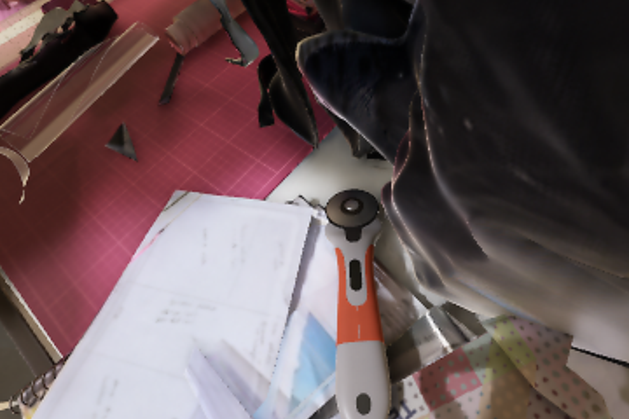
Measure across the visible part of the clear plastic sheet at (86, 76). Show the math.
Actual size ≈ 23.0 cm
Edges: (13, 146), (143, 23)
Size in pixels = √((143 - 13)² + (146 - 23)²) = 179 px
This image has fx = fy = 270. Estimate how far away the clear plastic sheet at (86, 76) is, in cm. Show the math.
Depth = focal length · actual size / size in pixels = 270 · 23.0 / 179 = 34.7 cm
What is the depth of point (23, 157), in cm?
33.8
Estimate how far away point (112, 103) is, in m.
0.363
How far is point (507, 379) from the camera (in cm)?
15.8
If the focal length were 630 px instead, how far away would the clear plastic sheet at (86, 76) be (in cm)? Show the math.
Depth = focal length · actual size / size in pixels = 630 · 23.0 / 179 = 80.9 cm
